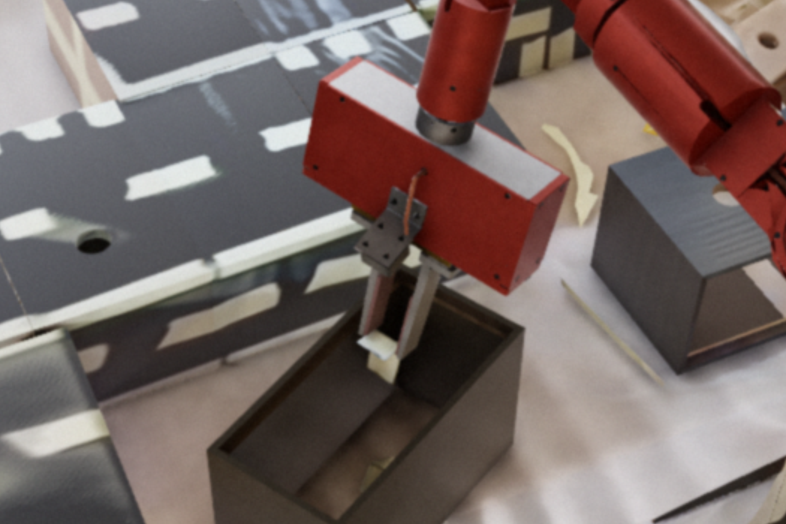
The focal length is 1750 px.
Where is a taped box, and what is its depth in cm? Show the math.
Location: (104, 214)
Endpoints: (37, 122), (160, 386)
Apparent span = √((160 − 37)² + (386 − 122)²) = 291 px
Real span ≈ 23.8 cm
Distance from the camera = focal length × real span / apparent span = 1750 × 23.8 / 291 = 143.1 cm
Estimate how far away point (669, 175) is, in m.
1.352
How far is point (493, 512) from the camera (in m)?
1.283
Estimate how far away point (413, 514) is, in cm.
121.4
